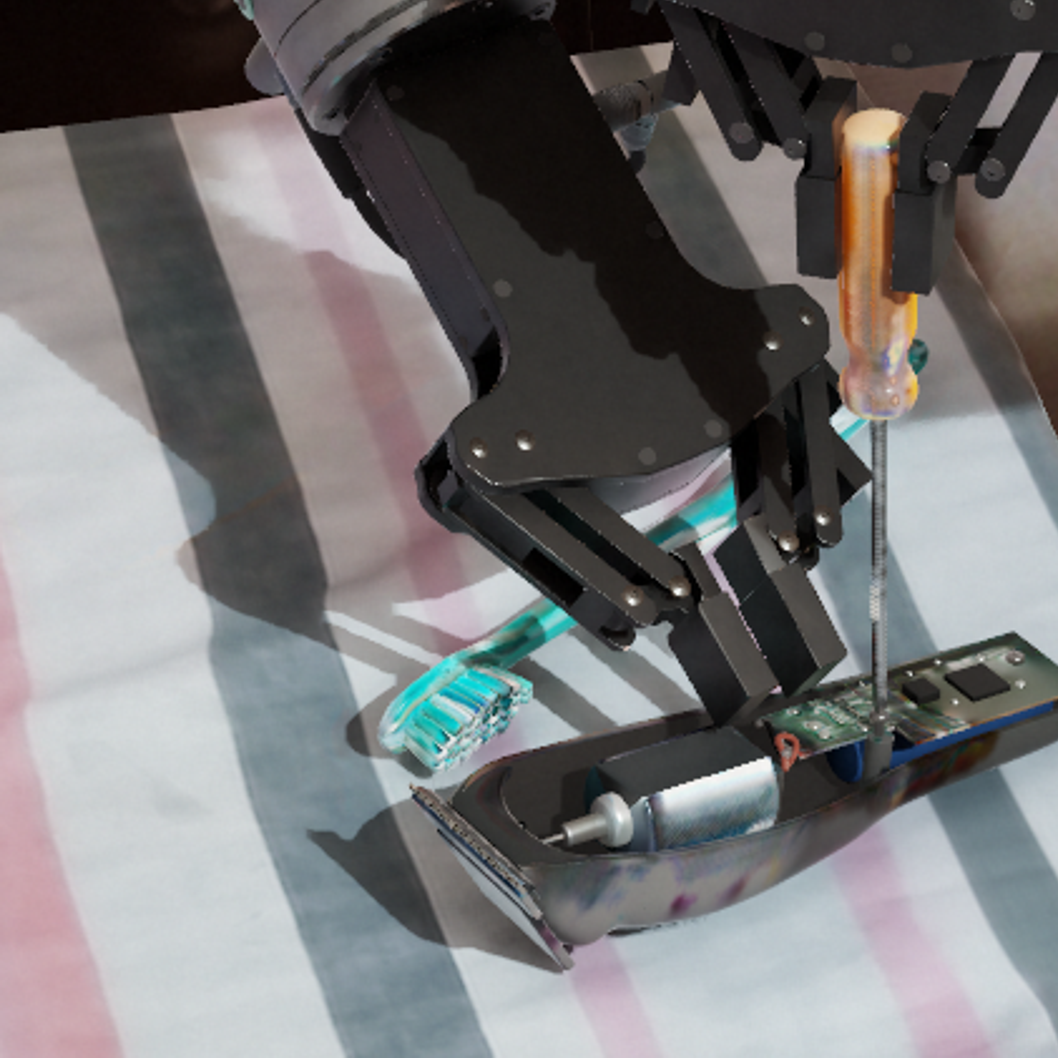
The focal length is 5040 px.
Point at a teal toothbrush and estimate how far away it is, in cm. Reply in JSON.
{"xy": [448, 714], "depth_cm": 101.8}
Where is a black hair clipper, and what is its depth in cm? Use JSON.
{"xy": [682, 825], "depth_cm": 97.4}
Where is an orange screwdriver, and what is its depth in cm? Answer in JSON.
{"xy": [873, 348], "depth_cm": 94.3}
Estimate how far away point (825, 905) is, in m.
0.99
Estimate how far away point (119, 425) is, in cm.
113.0
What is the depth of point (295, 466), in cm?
111.7
